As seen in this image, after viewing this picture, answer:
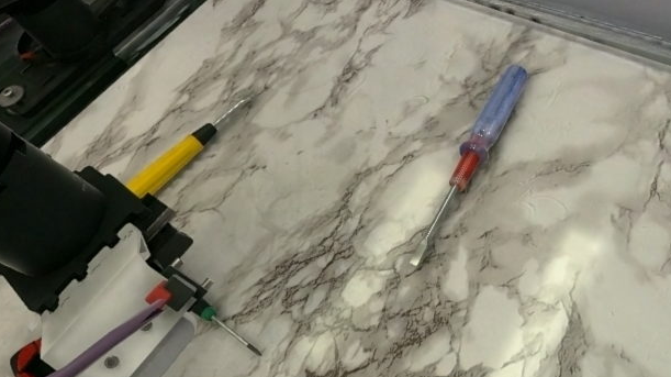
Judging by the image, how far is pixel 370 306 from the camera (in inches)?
13.19

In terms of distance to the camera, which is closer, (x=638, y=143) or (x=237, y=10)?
(x=638, y=143)

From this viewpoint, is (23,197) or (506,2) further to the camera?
(506,2)

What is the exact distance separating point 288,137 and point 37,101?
280 millimetres

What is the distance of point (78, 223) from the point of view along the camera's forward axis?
0.900 feet

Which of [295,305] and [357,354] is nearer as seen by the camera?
[357,354]

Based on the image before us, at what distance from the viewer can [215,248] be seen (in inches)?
15.67

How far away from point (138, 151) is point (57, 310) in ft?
0.801

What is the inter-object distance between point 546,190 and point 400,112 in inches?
5.71

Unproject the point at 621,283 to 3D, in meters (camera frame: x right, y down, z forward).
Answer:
(0.192, 0.063, 0.290)

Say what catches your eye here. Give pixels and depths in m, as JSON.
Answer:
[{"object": "yellow screwdriver", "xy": [152, 179], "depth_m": 0.432}]

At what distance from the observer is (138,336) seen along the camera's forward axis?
0.231 meters

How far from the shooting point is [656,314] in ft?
0.898

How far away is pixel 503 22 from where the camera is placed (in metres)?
0.438

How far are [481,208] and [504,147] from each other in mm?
59

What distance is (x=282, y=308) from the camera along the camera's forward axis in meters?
0.354

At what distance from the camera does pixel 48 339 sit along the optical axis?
0.769ft

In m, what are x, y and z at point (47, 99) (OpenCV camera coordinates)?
(-0.288, -0.091, 0.547)
